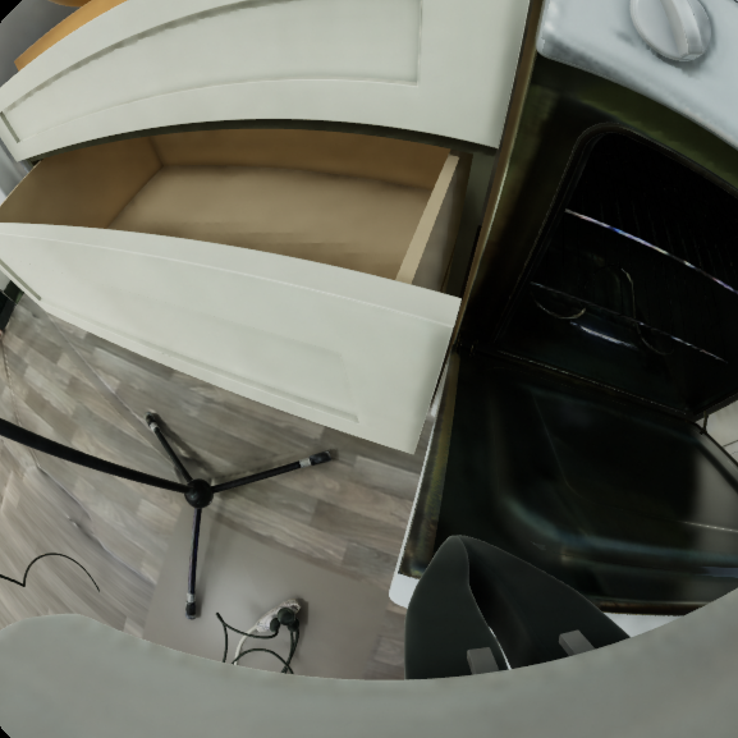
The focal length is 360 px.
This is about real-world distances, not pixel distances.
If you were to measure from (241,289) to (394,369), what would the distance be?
4.17 inches

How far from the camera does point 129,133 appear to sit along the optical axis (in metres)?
0.327

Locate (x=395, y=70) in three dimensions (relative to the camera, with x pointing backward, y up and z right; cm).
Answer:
(-20.1, 21.8, 1.6)

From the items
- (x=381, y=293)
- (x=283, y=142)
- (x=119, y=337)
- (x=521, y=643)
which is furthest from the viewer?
(x=283, y=142)

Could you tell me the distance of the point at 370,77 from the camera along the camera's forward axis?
0.211m

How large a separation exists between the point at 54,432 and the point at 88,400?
19.7 cm

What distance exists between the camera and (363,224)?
1.909 feet

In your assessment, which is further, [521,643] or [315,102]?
[315,102]

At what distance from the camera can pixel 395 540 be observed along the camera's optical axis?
2.441 feet

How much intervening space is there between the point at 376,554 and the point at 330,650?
26.1 cm

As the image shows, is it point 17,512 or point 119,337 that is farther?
point 17,512

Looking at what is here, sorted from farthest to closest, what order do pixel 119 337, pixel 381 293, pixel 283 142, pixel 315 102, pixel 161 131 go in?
pixel 283 142
pixel 119 337
pixel 161 131
pixel 315 102
pixel 381 293

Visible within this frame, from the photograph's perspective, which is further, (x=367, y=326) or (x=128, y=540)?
(x=128, y=540)

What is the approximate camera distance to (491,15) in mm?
135

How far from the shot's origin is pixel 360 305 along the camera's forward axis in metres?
0.174

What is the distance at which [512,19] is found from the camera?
0.435ft

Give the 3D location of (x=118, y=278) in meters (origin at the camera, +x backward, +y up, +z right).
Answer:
(-0.252, 0.078, -0.216)

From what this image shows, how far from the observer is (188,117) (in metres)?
0.273

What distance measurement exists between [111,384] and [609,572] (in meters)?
1.246

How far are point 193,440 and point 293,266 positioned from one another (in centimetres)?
83.4

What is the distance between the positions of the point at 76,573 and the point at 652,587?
50.25 inches

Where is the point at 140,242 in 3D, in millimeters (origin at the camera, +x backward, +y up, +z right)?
(-206, 88, -160)

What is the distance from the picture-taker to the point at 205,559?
2.409 feet
